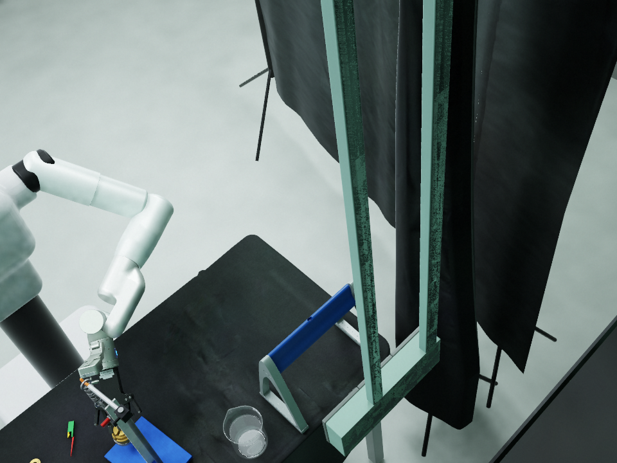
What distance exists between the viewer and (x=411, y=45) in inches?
51.13

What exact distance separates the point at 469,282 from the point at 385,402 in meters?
0.61

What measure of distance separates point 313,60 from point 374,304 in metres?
1.93

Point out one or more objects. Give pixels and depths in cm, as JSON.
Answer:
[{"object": "large glass beaker", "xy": [250, 431], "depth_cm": 172.8}, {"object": "retort stand", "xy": [152, 440], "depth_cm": 181.7}]

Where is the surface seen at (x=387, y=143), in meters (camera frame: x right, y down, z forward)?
(0.274, -0.305, 2.510)

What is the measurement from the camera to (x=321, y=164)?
11.098 ft

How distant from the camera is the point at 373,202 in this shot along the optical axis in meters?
3.20

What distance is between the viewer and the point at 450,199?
5.085 feet

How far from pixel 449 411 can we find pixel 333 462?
47.5 cm

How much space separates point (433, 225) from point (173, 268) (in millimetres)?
2207

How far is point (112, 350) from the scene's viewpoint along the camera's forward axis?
5.811 feet

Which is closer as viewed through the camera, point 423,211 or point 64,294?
point 423,211

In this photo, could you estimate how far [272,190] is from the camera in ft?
10.88

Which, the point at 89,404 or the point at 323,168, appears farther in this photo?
the point at 323,168

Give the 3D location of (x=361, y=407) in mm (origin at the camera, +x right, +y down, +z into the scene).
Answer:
(89, 294, 1217)

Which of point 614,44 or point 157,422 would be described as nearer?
point 614,44

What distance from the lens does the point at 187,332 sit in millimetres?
2014

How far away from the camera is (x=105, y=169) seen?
3.52 m
